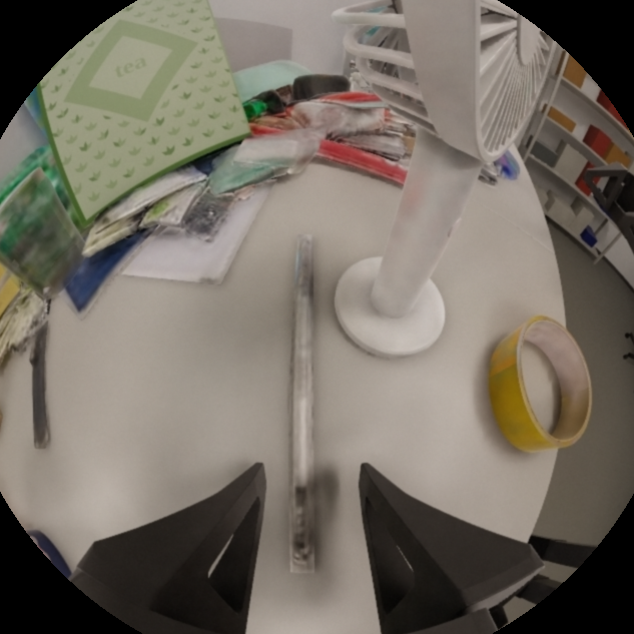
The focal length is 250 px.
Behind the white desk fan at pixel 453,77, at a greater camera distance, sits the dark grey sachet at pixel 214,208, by 16.9 cm.
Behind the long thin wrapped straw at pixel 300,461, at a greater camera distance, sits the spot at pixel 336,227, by 8.5 cm.
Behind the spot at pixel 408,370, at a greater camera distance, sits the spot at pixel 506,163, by 13.9 cm.
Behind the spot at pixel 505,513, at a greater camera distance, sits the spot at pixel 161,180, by 10.0 cm.
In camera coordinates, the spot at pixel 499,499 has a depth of 9.4 cm.
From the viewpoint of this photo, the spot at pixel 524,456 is 10.5 cm away.
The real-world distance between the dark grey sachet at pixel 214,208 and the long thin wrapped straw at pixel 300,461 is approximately 20.2 cm.
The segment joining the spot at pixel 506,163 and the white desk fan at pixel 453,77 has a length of 43.9 cm.
